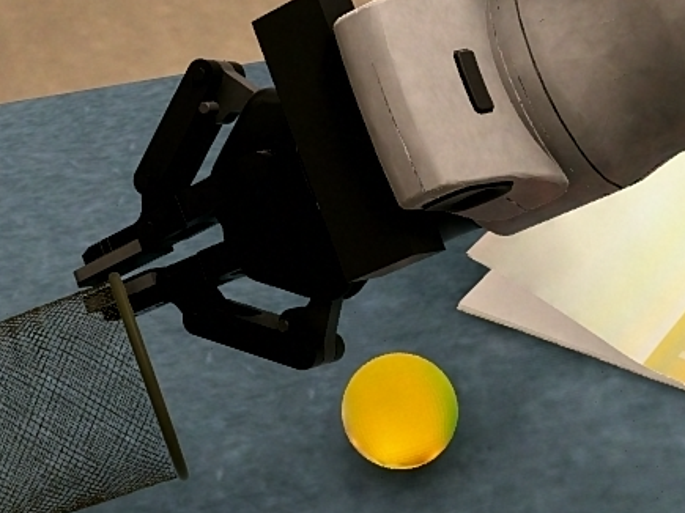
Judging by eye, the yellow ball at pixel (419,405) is twenty-six inches from the camera.
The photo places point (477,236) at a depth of thirty-three inches.
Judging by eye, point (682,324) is thirty inches from the camera.
